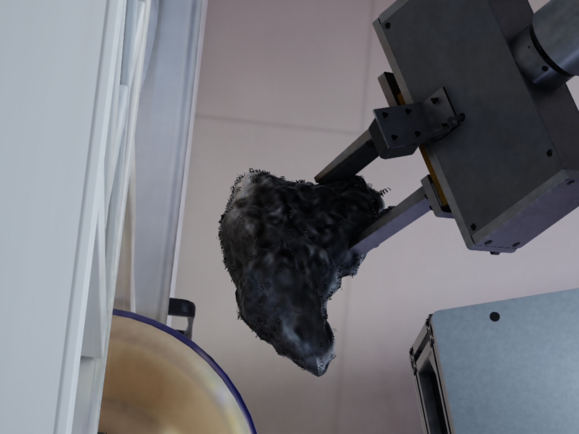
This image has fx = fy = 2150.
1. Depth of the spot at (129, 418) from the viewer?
Approximately 1.50 metres
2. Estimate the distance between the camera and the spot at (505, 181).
Approximately 1.25 metres
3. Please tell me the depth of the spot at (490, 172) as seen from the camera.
Approximately 1.26 metres
